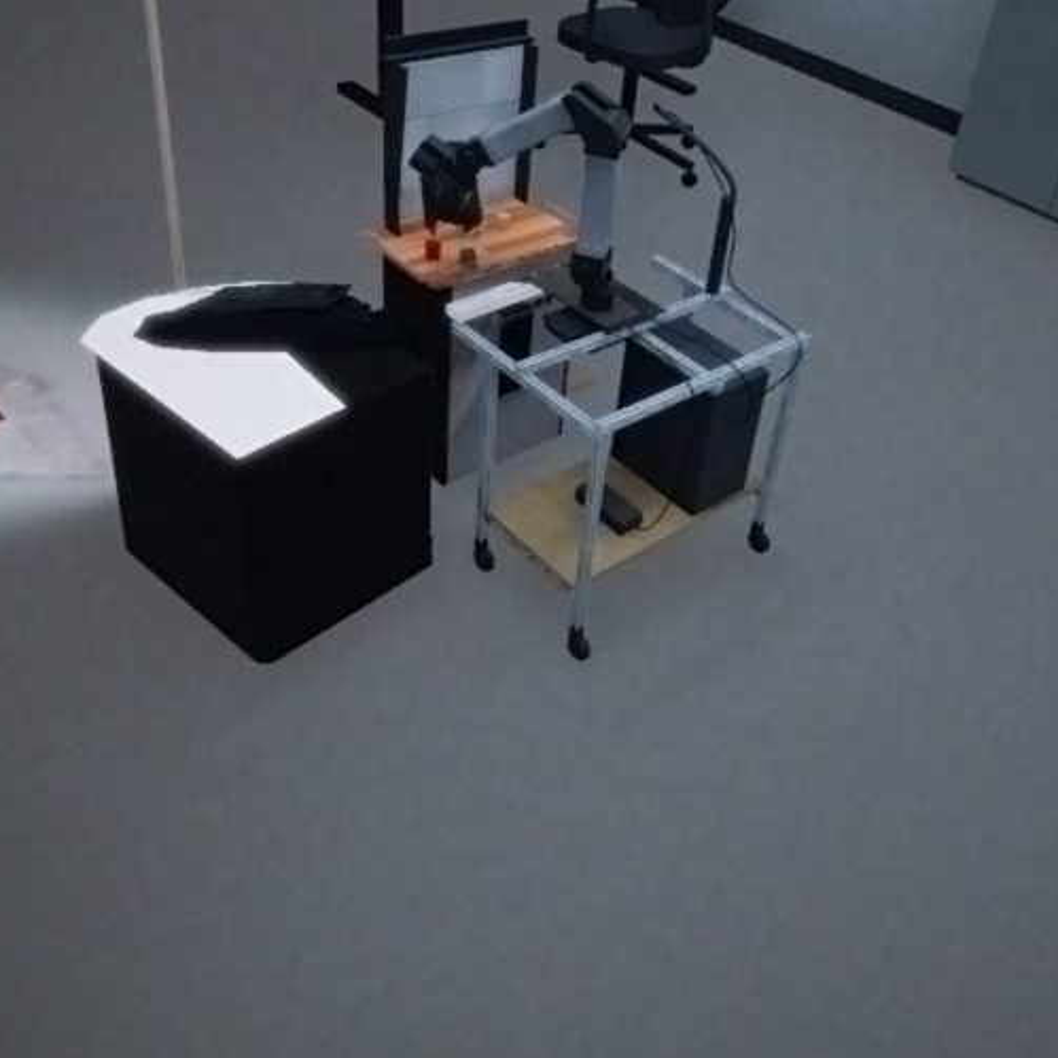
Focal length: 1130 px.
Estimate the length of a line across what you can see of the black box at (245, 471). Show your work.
Actual size ≈ 61.7 cm
Opposite edges: (118, 499), (432, 431)
Size in the image = √((432 − 118)² + (499 − 431)²) = 321 px
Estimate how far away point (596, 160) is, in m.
1.958
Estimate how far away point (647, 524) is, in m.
2.245
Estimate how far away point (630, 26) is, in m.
3.958
